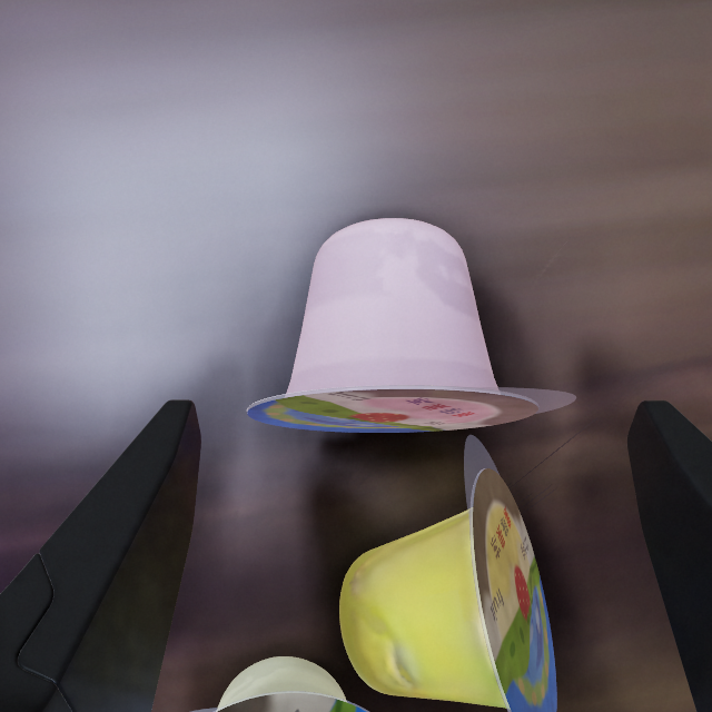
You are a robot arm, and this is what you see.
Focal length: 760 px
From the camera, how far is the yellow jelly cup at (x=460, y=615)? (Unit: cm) around 13 cm
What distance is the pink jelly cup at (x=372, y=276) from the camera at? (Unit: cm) around 12 cm
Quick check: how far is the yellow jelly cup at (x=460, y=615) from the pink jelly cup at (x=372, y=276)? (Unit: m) around 0.06 m
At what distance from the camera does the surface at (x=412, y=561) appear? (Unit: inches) around 5 in
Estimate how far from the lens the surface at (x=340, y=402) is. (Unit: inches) around 5 in
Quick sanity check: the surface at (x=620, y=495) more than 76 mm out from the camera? yes
